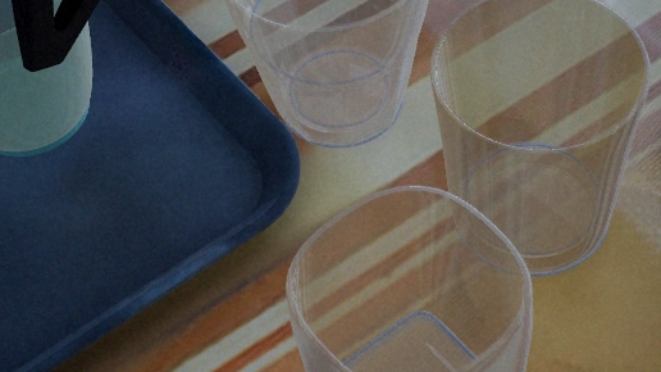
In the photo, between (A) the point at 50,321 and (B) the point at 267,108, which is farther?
(B) the point at 267,108

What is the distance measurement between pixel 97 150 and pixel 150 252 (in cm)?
5.3

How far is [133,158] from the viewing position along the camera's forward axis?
0.55 meters

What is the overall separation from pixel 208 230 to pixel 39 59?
10.7cm

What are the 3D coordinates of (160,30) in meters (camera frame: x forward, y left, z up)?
(0.574, 0.068, 0.062)

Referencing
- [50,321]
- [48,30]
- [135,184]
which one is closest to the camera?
[48,30]

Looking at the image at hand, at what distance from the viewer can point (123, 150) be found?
0.55 meters

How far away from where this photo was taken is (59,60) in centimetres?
45.4

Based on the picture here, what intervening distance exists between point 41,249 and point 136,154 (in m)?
0.05

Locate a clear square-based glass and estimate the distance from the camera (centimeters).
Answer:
(454, 298), 47.1 centimeters

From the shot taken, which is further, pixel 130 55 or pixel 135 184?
pixel 130 55

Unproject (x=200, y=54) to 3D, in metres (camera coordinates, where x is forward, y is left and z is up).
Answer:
(0.560, 0.051, 0.051)

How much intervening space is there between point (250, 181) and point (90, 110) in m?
0.07

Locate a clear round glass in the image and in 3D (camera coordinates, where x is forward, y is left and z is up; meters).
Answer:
(559, 157), at (0.437, -0.070, 0.009)

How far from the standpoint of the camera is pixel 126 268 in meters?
0.52

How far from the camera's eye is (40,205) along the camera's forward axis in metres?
0.54

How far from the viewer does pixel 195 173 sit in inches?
21.24

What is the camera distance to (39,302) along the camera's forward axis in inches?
20.12

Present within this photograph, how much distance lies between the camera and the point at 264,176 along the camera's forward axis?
53.5cm
